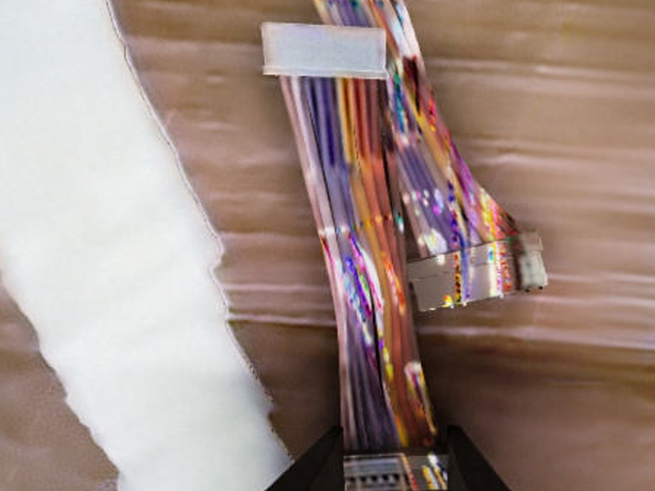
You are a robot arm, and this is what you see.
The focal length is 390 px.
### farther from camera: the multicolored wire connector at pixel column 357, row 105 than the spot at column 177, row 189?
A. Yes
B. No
B.

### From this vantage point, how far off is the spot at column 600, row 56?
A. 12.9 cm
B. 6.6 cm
B.

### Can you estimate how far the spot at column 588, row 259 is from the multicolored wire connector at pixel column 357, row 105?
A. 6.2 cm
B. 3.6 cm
A.

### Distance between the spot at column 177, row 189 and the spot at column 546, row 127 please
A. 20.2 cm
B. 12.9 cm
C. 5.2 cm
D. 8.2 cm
D.

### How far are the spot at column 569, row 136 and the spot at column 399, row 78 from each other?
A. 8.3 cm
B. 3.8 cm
B.

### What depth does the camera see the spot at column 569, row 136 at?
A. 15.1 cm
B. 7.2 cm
B.

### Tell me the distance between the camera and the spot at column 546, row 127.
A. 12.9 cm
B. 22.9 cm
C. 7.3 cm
C.

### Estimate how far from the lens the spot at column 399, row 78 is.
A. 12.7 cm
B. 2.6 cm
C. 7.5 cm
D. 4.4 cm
C.

